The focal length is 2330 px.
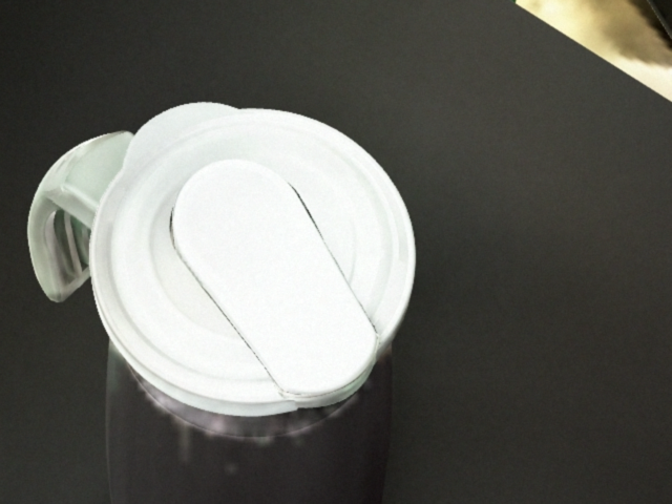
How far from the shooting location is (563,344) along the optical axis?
87.1cm

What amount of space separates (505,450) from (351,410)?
0.207m

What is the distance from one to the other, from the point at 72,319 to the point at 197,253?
258 millimetres

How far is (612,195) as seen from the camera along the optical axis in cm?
89.8

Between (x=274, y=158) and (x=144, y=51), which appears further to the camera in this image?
(x=144, y=51)

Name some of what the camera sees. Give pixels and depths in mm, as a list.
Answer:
- white lid (279, 256): 618 mm

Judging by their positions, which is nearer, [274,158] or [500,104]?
[274,158]

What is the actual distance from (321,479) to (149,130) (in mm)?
119

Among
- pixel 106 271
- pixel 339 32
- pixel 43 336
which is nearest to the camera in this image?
pixel 106 271

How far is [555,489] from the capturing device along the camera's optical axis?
0.847 m

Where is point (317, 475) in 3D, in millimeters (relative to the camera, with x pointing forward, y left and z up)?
(678, 5, -65)

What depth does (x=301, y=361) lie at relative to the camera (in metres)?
0.606

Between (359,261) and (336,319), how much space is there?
0.061 ft

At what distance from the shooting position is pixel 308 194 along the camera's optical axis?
2.057 ft

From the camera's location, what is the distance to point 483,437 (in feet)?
2.804

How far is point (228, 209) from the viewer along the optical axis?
623 millimetres

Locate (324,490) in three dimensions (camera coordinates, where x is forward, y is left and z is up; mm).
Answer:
(691, 3, -71)

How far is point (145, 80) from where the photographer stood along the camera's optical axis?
2.987 feet
